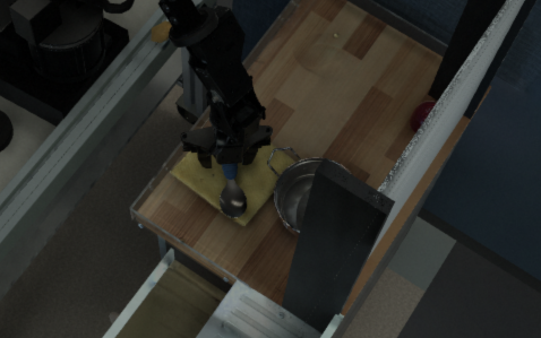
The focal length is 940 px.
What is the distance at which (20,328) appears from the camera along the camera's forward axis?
5.014ft

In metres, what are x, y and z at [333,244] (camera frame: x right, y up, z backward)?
(0.052, -0.063, -0.777)

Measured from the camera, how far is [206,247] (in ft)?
3.478

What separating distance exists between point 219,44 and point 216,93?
51mm

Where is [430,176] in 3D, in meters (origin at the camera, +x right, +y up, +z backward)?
(0.190, -0.009, -1.111)

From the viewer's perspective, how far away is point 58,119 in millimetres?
1138

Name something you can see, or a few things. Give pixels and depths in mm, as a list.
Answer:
- open drawer (125,318): 1101 mm
- spoon (232,193): 1078 mm

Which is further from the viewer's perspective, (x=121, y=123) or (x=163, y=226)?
(x=121, y=123)

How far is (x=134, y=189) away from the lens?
1.636 m

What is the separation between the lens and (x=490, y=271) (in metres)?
1.613

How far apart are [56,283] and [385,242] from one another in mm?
694

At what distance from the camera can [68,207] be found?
55.61 inches

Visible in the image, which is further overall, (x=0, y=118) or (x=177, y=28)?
(x=0, y=118)

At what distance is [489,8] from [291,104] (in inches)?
11.21

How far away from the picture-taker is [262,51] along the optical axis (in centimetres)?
116.6

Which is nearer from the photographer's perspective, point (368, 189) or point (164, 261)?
point (368, 189)

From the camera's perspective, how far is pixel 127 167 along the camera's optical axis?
5.417 ft

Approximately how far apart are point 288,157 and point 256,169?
0.040 metres
